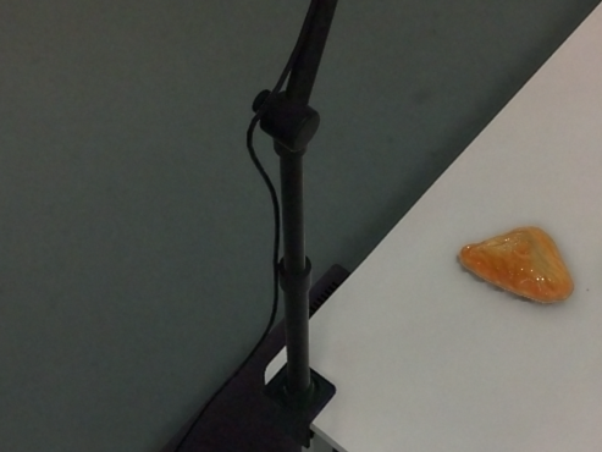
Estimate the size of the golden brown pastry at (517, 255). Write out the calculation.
Real size ≈ 12.5 cm
Opposite edges: (486, 240), (573, 284)
Size in pixels = √((573 - 486)² + (284 - 240)²) = 97 px
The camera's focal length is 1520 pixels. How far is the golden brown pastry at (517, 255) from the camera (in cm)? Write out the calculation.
Depth = focal length · real size / size in pixels = 1520 · 12.5 / 97 = 195.9 cm
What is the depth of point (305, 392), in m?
1.876
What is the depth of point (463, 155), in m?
2.050
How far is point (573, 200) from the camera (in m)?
2.017
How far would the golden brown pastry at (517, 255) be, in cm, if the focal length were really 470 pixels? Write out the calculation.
Depth = focal length · real size / size in pixels = 470 · 12.5 / 97 = 60.6 cm
